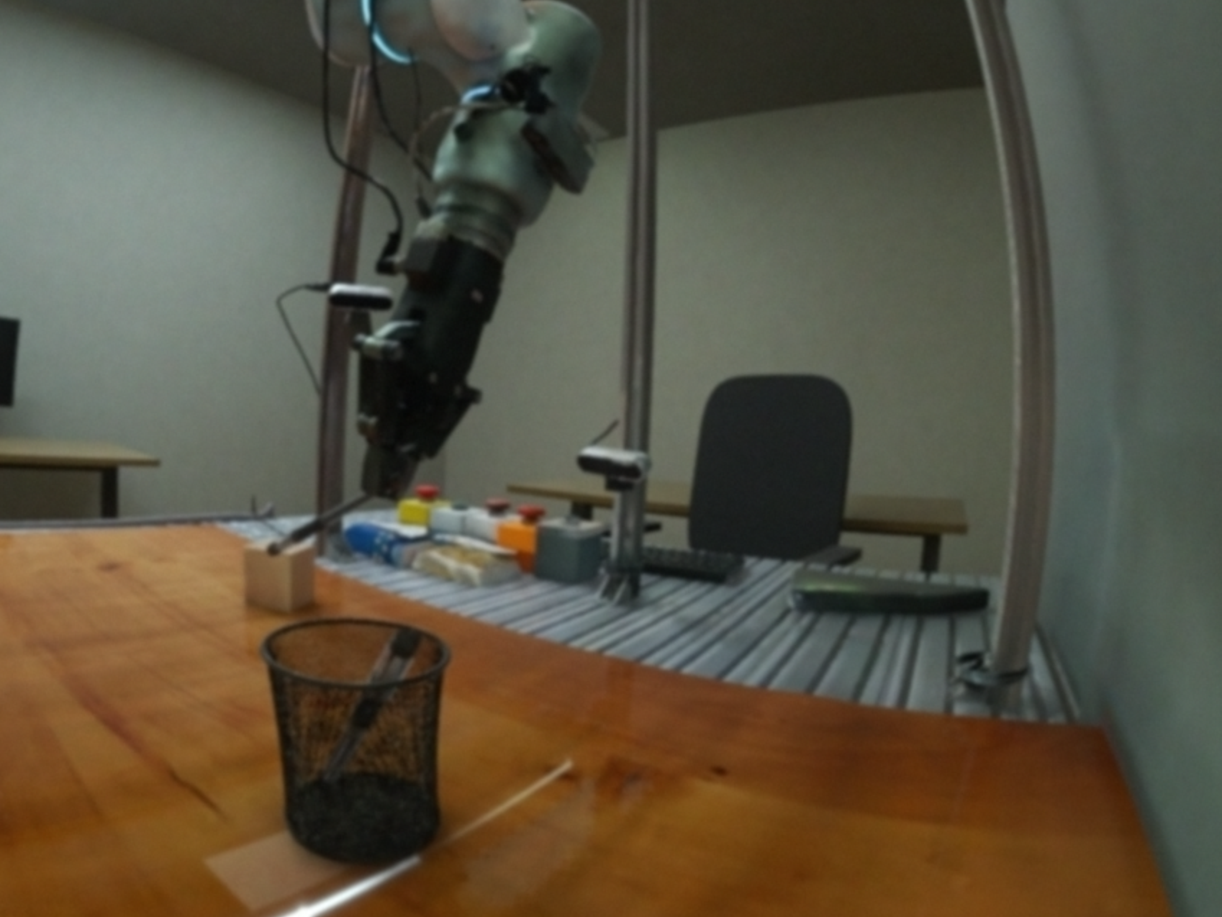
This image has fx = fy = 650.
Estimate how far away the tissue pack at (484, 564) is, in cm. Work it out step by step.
Physical size ≈ 13.3 cm
Opposite edges: (427, 549), (522, 575)
Size in pixels = √((522 - 427)² + (575 - 549)²) = 98 px
Depth = focal length · physical size / size in pixels = 650 · 13.3 / 98 = 88.2 cm
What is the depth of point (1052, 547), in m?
0.605
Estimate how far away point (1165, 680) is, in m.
0.219
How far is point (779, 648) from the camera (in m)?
0.573
